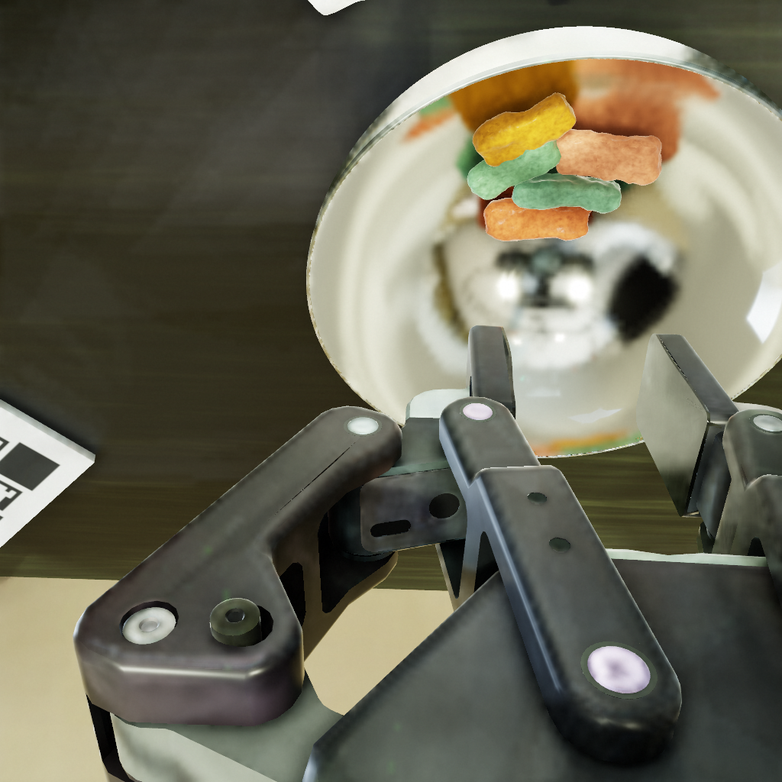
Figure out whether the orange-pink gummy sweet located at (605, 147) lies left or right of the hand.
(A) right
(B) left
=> (A) right
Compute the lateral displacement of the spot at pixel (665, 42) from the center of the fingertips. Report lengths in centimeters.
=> 1.4 cm to the right.
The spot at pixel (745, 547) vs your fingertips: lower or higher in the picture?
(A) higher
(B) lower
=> (B) lower
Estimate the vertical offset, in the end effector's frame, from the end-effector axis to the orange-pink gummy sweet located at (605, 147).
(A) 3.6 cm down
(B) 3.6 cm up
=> (B) 3.6 cm up
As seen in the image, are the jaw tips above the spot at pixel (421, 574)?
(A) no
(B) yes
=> (B) yes
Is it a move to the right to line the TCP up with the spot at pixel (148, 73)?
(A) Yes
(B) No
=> (B) No
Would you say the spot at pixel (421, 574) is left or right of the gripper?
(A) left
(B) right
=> (A) left
